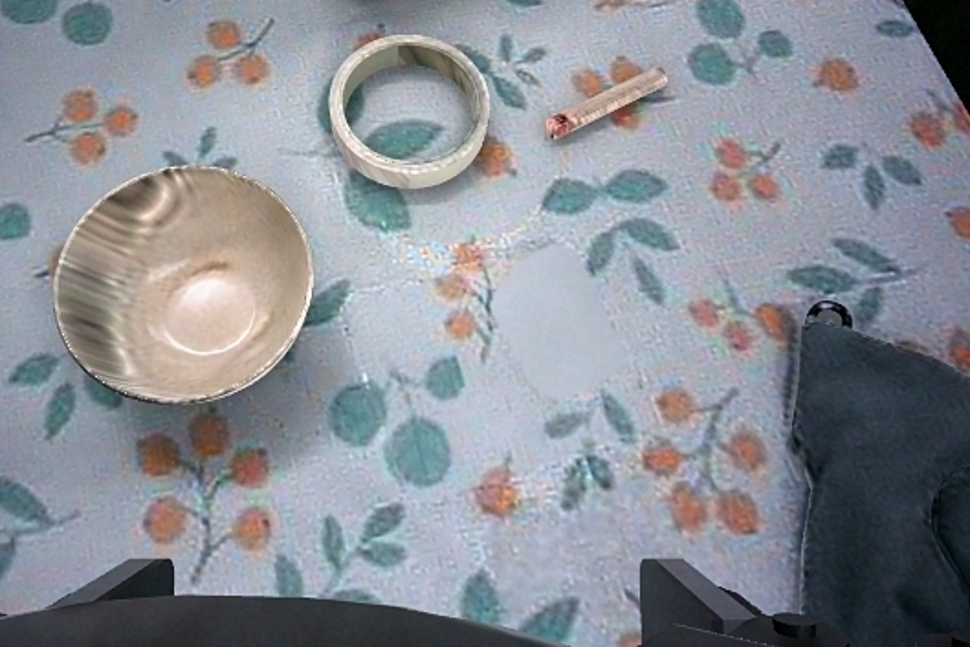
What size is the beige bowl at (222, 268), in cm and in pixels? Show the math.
Real size ≈ 11.8 cm
Edges: (53, 285), (313, 285)
Size in pixels = 313 - 53 = 260 px
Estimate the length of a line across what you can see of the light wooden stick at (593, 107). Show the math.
Real size ≈ 8.5 cm
Edges: (545, 131), (665, 73)
Size in pixels = √((665 - 545)² + (131 - 73)²) = 133 px
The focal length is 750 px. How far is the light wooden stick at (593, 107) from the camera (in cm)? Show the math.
Depth = focal length × real size / size in pixels = 750 × 8.5 / 133 = 47.9 cm
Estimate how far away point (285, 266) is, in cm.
39.0
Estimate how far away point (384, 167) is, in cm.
41.3
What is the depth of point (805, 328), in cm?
41.0
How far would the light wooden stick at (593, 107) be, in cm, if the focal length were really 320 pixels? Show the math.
Depth = focal length × real size / size in pixels = 320 × 8.5 / 133 = 20.5 cm
